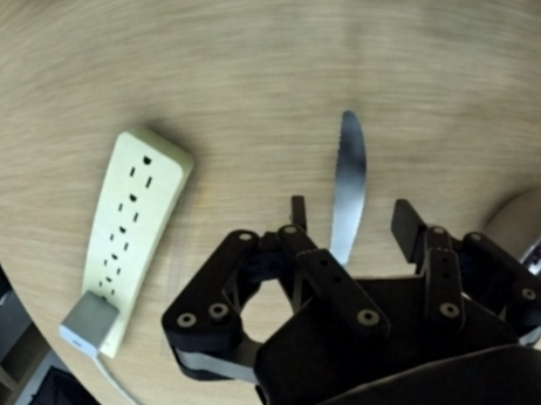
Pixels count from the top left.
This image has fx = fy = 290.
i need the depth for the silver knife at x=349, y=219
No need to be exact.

0.19 m

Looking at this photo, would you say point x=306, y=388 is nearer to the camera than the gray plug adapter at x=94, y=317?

Yes

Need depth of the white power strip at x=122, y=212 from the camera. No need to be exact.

0.18 m

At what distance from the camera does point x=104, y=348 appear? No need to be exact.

0.26 m

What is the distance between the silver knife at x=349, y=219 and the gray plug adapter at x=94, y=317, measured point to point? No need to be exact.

0.22 m

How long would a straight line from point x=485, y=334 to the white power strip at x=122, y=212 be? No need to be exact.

0.20 m

